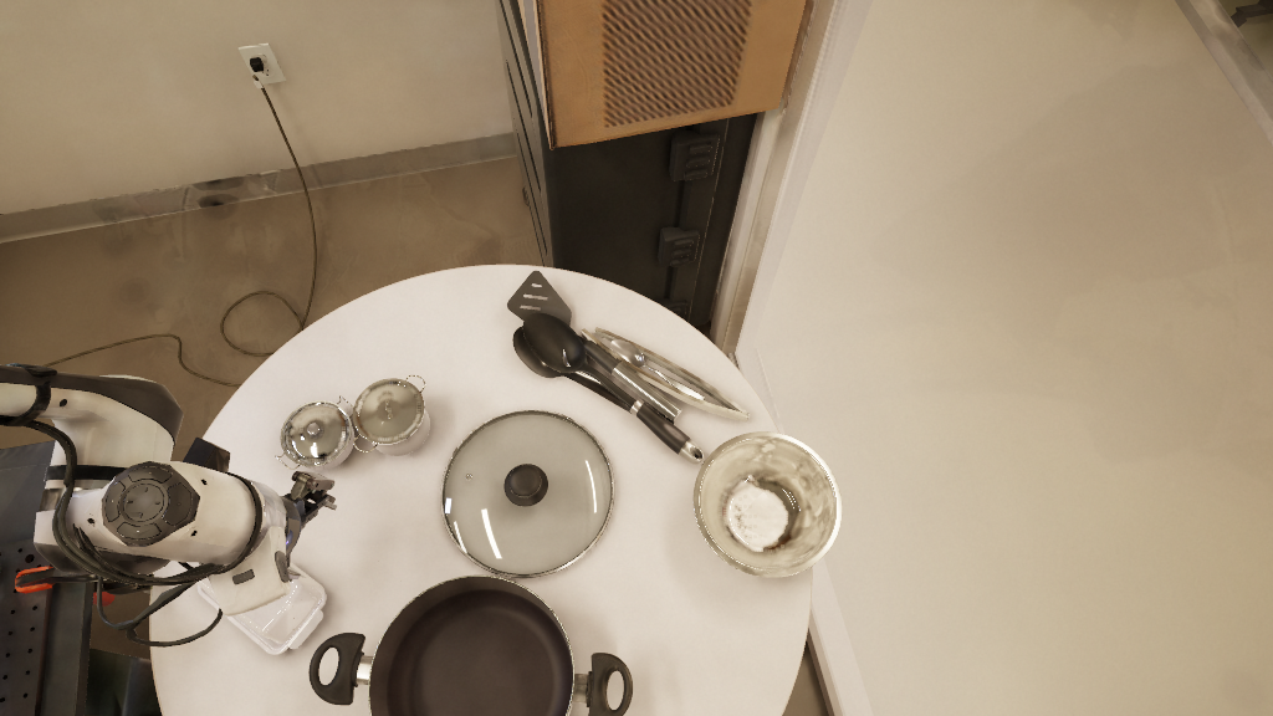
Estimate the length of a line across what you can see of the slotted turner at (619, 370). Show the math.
Actual size: about 18.4 cm
Edge pixels: (583, 343), (678, 415)
Size in pixels = sqrt((678 - 583)^2 + (415 - 343)^2) = 119 px
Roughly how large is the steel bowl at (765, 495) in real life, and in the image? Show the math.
Actual size: about 20.0 cm
Edge pixels: (713, 450), (821, 558)
Size in pixels = sqrt((821 - 713)^2 + (558 - 450)^2) = 153 px
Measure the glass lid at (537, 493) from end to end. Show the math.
Actual size: about 24.8 cm
Edge pixels: (440, 493), (615, 493)
Size in pixels = 615 - 440 = 175 px
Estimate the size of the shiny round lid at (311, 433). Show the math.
Actual size: about 9.1 cm
Edge pixels: (284, 433), (349, 433)
Size in pixels = 349 - 284 = 65 px
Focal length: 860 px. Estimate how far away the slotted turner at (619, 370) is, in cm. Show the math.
Depth = focal length * actual size / size in pixels = 860 * 18.4 / 119 = 133.0 cm
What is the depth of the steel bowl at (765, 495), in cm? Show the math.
Depth = focal length * actual size / size in pixels = 860 * 20.0 / 153 = 112.4 cm
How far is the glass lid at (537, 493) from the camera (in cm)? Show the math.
Depth = focal length * actual size / size in pixels = 860 * 24.8 / 175 = 121.9 cm
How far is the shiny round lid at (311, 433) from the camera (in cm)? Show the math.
Depth = focal length * actual size / size in pixels = 860 * 9.1 / 65 = 120.4 cm
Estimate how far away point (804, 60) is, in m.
1.20
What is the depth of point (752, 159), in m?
1.50
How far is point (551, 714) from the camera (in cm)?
110.5
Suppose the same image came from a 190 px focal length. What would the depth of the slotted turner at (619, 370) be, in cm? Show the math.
Depth = focal length * actual size / size in pixels = 190 * 18.4 / 119 = 29.4 cm
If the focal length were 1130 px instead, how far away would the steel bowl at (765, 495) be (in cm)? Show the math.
Depth = focal length * actual size / size in pixels = 1130 * 20.0 / 153 = 147.7 cm
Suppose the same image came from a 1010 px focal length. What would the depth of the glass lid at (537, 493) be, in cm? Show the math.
Depth = focal length * actual size / size in pixels = 1010 * 24.8 / 175 = 143.1 cm
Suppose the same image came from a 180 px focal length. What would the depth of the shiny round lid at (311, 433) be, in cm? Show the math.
Depth = focal length * actual size / size in pixels = 180 * 9.1 / 65 = 25.2 cm
